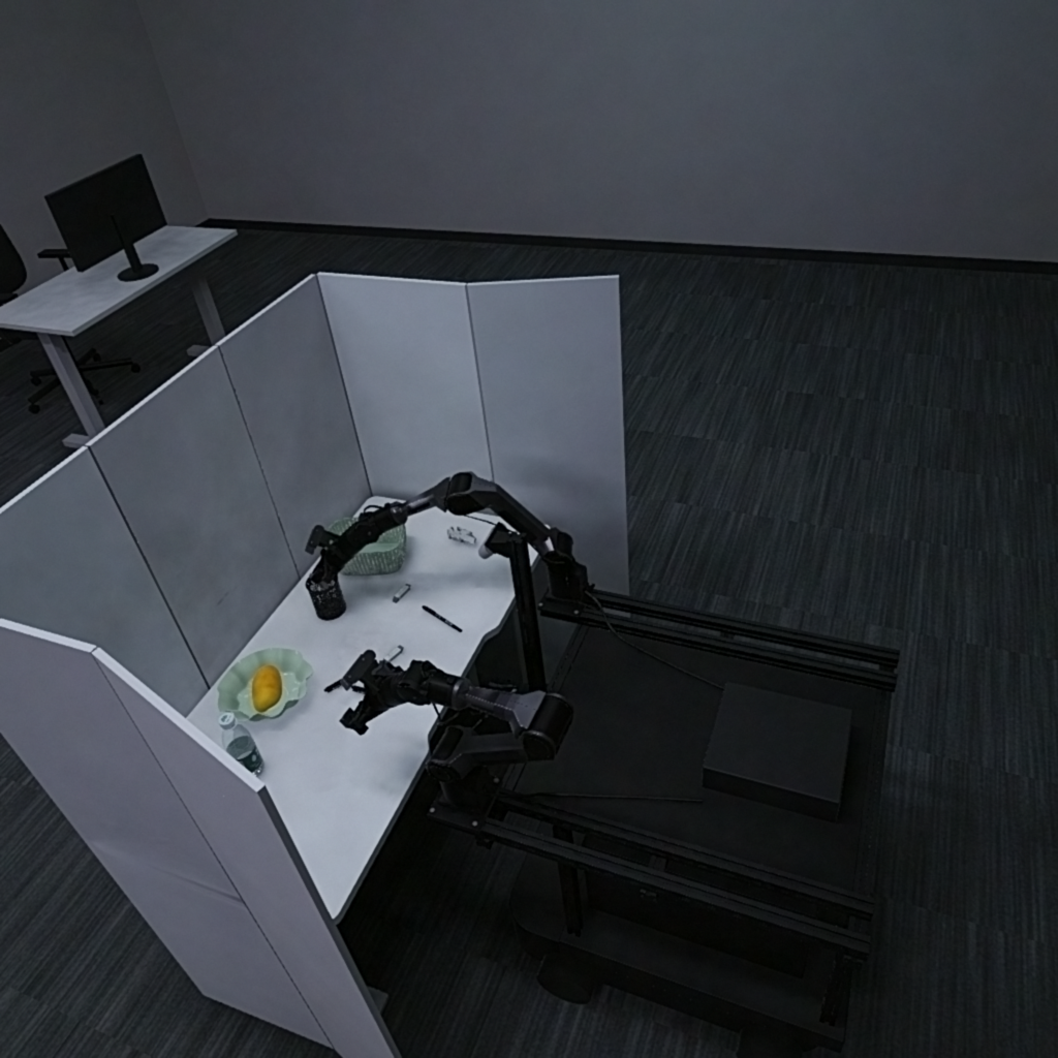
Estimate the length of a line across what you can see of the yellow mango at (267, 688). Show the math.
True size: about 11.0 cm
Edge pixels: (267, 665), (267, 710)
Apparent size = 710 - 665 = 45 px
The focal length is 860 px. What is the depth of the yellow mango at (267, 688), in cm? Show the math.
Distance from the camera = focal length * true size / apparent size = 860 * 11.0 / 45 = 210.2 cm
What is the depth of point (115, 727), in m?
1.332
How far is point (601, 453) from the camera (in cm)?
230.1
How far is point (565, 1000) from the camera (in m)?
2.143
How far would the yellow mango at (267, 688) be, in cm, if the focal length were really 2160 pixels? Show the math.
Distance from the camera = focal length * true size / apparent size = 2160 * 11.0 / 45 = 528.0 cm
